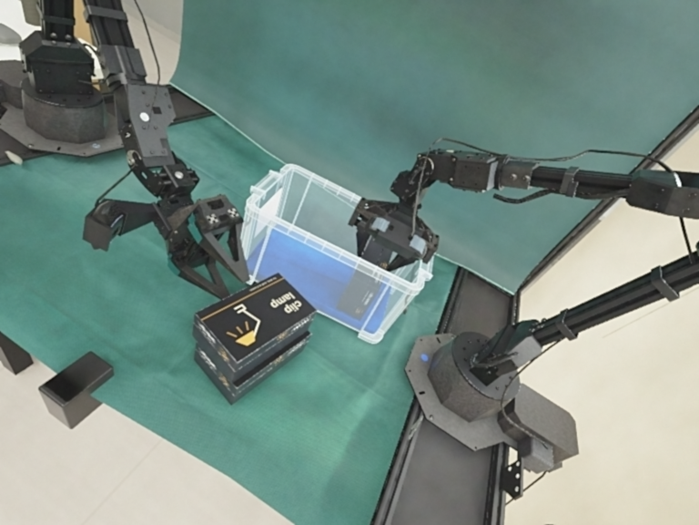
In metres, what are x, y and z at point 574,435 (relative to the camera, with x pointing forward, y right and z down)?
(0.570, 0.369, 0.282)

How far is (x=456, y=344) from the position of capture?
57.3 cm

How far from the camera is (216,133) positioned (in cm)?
96.1

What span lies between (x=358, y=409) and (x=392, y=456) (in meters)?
0.082

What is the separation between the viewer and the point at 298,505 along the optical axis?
426mm

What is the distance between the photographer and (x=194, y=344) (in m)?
0.520

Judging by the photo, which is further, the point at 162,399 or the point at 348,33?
the point at 348,33

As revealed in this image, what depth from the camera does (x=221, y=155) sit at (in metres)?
0.896

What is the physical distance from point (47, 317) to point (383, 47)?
0.796m

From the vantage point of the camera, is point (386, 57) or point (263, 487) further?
point (386, 57)

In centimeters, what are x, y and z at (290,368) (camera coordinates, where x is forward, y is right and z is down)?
(54.9, -9.3, 16.7)

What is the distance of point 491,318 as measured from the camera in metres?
0.830

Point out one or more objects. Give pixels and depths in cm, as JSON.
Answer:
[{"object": "black box", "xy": [242, 332], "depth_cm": 44.6}]

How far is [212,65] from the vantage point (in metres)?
0.971

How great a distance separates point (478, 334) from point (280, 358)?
1.121 ft

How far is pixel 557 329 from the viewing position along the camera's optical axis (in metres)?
0.462

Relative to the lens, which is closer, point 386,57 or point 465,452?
point 465,452

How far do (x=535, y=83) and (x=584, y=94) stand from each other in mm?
92
